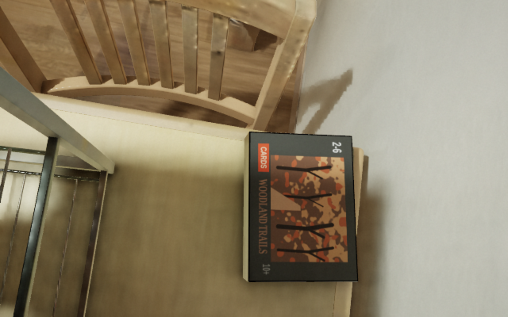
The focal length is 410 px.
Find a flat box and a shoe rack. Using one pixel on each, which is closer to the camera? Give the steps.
Flat box: pixel (302, 168), depth ≈ 54.6 cm
Shoe rack: pixel (23, 111), depth ≈ 26.3 cm
Depths: 26.3 < 54.6
Closer: shoe rack
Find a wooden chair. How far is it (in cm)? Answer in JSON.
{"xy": [292, 14], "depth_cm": 53.6}
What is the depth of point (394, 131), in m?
0.594
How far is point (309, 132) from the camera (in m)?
1.112
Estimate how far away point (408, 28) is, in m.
0.613
